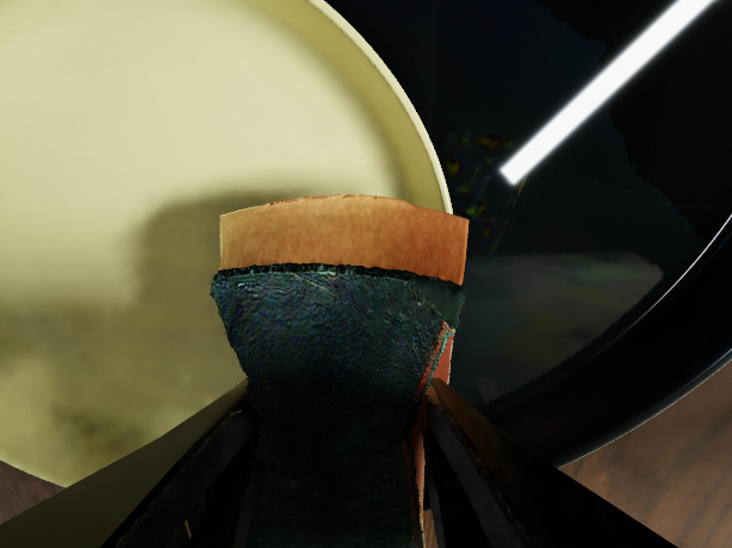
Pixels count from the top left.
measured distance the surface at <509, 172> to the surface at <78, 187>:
14.0 centimeters
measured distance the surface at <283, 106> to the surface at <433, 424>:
9.8 centimeters
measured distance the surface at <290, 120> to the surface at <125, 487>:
10.1 centimeters
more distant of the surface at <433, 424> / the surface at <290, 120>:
the surface at <290, 120>
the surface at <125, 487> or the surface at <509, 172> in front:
the surface at <125, 487>
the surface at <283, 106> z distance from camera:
11.7 centimeters
